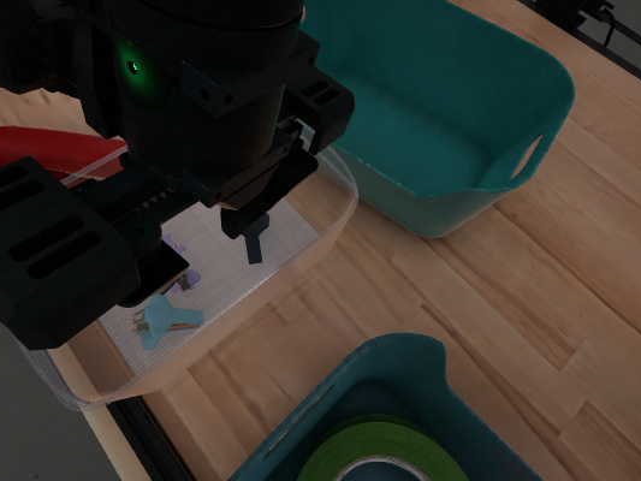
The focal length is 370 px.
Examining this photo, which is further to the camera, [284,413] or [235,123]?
[284,413]

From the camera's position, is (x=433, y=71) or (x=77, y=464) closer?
(x=433, y=71)

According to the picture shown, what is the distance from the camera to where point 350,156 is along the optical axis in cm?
33.1

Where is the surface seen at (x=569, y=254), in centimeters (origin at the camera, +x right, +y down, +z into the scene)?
(26.4, 1.5, 39.4)

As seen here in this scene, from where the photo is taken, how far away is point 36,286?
0.098 metres

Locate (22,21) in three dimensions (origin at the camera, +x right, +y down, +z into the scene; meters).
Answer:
(-0.098, -0.072, 0.121)

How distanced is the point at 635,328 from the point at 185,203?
43.5 centimetres

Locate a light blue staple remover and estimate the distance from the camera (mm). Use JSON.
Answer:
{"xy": [154, 314], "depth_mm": 288}

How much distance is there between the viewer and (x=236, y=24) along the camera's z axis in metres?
0.093

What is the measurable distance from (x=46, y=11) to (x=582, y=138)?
1.778ft

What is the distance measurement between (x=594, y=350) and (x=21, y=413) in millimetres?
1339

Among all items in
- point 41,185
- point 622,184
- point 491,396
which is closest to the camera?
point 41,185

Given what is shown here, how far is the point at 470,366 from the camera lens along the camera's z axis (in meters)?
0.337

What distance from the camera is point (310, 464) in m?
0.249

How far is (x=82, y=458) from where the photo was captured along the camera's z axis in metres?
0.992

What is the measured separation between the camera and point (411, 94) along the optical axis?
1.460ft

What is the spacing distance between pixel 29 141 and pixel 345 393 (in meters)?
0.366

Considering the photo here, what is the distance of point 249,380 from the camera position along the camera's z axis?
1.042ft
